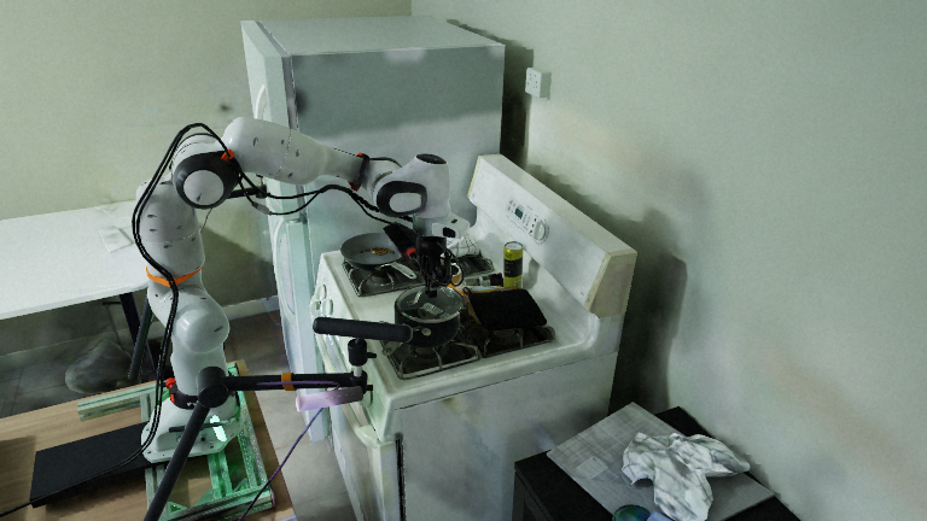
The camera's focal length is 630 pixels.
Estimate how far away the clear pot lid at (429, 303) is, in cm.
156.1
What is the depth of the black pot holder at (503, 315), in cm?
170.2
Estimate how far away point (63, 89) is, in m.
2.520
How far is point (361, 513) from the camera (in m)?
2.006
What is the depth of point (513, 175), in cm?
194.2
